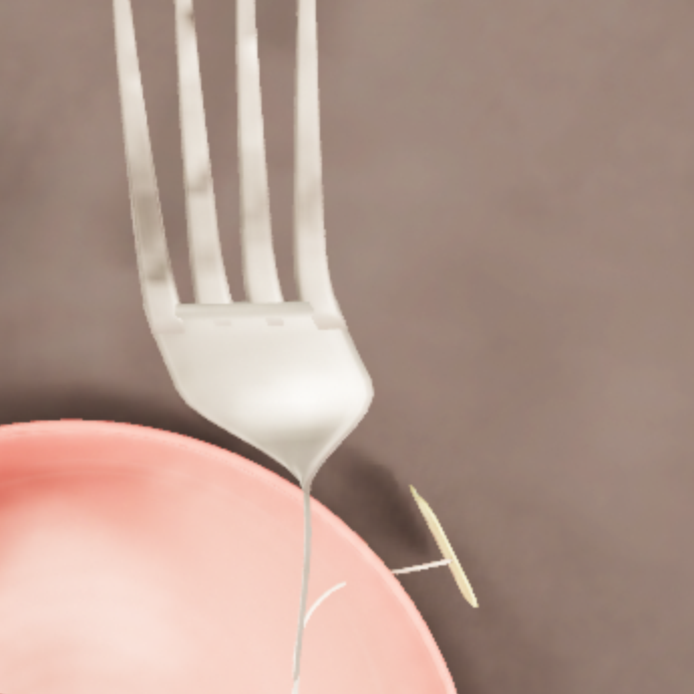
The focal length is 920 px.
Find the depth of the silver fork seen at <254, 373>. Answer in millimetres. 108
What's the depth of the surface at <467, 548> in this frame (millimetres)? 224
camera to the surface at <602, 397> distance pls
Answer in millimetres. 227
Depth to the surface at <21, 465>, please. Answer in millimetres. 208
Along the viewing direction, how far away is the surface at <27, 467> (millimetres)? 209
